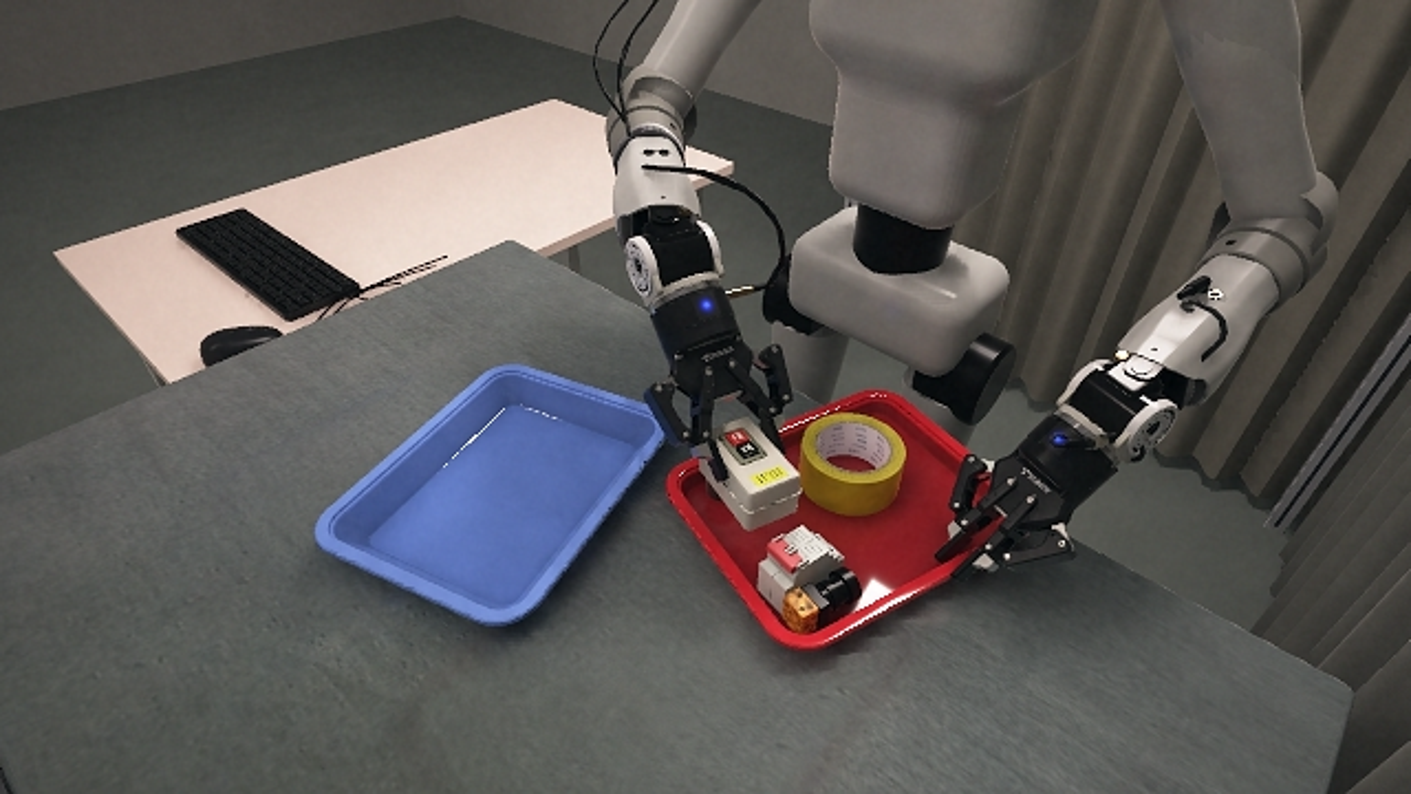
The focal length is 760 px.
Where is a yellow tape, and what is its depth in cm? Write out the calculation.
Position in the image: (876, 497)
Edges: (800, 453), (901, 475)
Apparent size = √((901 − 800)² + (475 − 453)²) = 103 px
Physical size ≈ 10.5 cm
Depth = focal length × physical size / apparent size = 760 × 10.5 / 103 = 77.5 cm
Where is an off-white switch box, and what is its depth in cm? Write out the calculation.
Position in the image: (759, 490)
Edges: (719, 496), (778, 451)
Apparent size = √((778 − 719)² + (496 − 451)²) = 74 px
Physical size ≈ 6.9 cm
Depth = focal length × physical size / apparent size = 760 × 6.9 / 74 = 70.9 cm
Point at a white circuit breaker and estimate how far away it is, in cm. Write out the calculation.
Position in the image: (783, 561)
Edges: (759, 590), (825, 540)
Apparent size = √((825 − 759)² + (590 − 540)²) = 83 px
Physical size ≈ 7.9 cm
Depth = focal length × physical size / apparent size = 760 × 7.9 / 83 = 72.3 cm
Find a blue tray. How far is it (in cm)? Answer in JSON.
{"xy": [431, 512], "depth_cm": 80.0}
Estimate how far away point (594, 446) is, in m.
0.88
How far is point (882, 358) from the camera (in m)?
2.29
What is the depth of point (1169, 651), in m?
0.68
